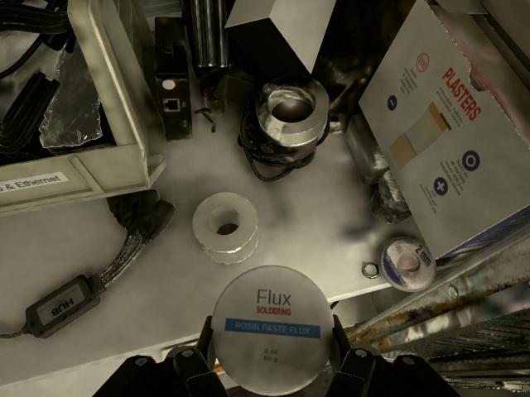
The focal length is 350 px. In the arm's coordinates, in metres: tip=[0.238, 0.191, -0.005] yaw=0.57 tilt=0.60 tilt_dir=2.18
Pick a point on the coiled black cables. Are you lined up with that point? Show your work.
Coiled black cables: at (40, 23)
Spot straight below the gripper: (271, 328)
Gap right in the image ≈ -0.170 m
Gap up in the image ≈ 0.209 m
Image right, in the arm's axes = (cos(yaw), sin(yaw)) = (cos(0.57), sin(0.57)) = (0.842, 0.540)
Image up, in the arm's axes = (-sin(yaw), cos(yaw)) = (-0.540, 0.842)
Move = gap right × image right + gap up × image up = -0.170 × (0.842, 0.540) + 0.209 × (-0.540, 0.842) = (-0.256, 0.084) m
New position = tip + move = (0.238, 0.191) + (-0.256, 0.084) = (-0.018, 0.275) m
Length of the move = √((-0.256)² + 0.084²) = 0.269 m
Lined up (within 0.02 m)? 0.269 ≥ 0.02, so no
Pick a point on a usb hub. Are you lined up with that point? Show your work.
Usb hub: at (133, 210)
Spot straight below the gripper: (271, 328)
Gap right in the image ≈ -0.123 m
Gap up in the image ≈ 0.107 m
Image right, in the arm's axes = (cos(yaw), sin(yaw)) = (cos(0.57), sin(0.57)) = (0.842, 0.540)
Image up, in the arm's axes = (-sin(yaw), cos(yaw)) = (-0.540, 0.842)
Move = gap right × image right + gap up × image up = -0.123 × (0.842, 0.540) + 0.107 × (-0.540, 0.842) = (-0.161, 0.024) m
New position = tip + move = (0.238, 0.191) + (-0.161, 0.024) = (0.077, 0.215) m
Length of the move = √((-0.161)² + 0.024²) = 0.163 m
Lined up (within 0.02 m)? 0.163 ≥ 0.02, so no
